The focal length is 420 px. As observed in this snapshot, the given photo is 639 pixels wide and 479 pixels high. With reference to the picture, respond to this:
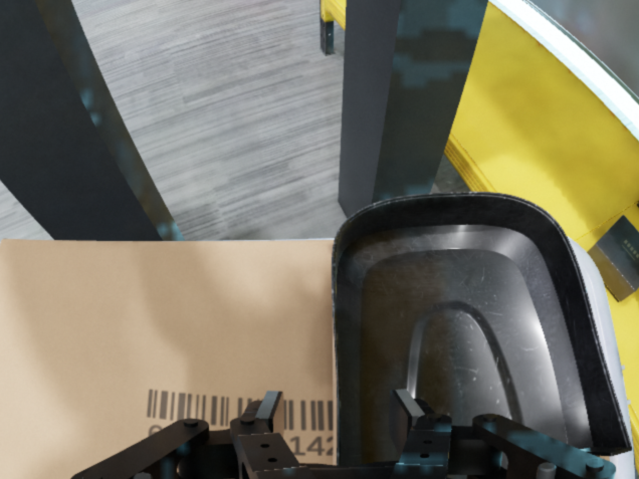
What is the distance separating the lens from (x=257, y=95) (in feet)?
3.867

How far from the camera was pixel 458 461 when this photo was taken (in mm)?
123

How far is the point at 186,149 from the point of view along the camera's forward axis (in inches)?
42.49

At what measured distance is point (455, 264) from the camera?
0.828 feet

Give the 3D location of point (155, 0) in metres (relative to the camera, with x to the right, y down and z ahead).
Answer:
(-0.731, -1.036, 1.526)

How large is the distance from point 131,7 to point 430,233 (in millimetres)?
1841

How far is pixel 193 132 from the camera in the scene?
1.110m

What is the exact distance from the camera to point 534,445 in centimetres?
10.1

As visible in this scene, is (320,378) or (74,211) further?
(74,211)

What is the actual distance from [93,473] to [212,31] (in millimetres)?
1561

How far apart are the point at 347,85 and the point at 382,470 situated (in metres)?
0.646

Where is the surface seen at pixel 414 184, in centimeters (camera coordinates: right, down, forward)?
(18.0, -10.3, 77.1)

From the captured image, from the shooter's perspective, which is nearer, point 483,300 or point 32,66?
point 483,300

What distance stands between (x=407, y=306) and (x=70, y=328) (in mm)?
213

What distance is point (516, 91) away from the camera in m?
0.864

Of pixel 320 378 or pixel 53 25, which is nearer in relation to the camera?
pixel 320 378

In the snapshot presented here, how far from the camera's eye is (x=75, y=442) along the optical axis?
202 mm

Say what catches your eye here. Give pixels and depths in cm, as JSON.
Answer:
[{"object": "small box", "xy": [616, 248], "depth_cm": 59.4}]
